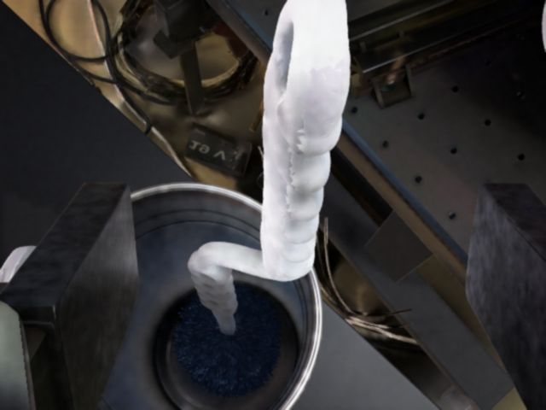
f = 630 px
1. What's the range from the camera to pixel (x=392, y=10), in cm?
39.1 cm.
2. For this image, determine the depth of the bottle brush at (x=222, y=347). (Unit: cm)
33.0 cm.
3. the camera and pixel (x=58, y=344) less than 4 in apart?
Yes.
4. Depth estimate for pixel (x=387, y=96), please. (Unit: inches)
16.3 in.
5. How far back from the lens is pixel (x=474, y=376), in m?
1.018 m.
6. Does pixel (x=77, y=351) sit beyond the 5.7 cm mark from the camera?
Yes.
